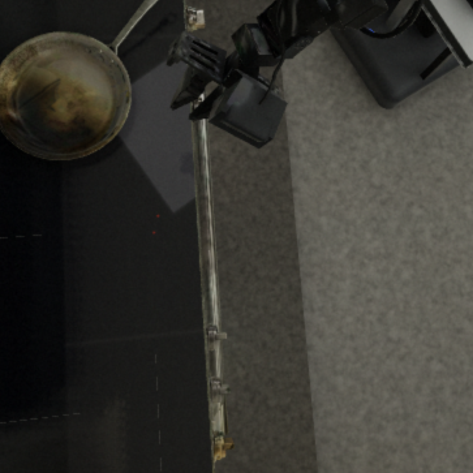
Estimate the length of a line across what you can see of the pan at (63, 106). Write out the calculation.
Real span ≈ 17.0 cm
Opposite edges: (77, 32), (119, 129)
Apparent span = √((119 − 77)² + (129 − 32)²) = 106 px
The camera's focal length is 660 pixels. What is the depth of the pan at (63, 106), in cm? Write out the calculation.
Distance from the camera = focal length × real span ÷ apparent span = 660 × 17.0 ÷ 106 = 105.8 cm
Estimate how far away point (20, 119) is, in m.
1.034
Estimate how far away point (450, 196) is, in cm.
205.2
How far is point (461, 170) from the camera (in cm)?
207.6
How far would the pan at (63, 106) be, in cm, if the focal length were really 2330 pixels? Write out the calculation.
Distance from the camera = focal length × real span ÷ apparent span = 2330 × 17.0 ÷ 106 = 373.7 cm
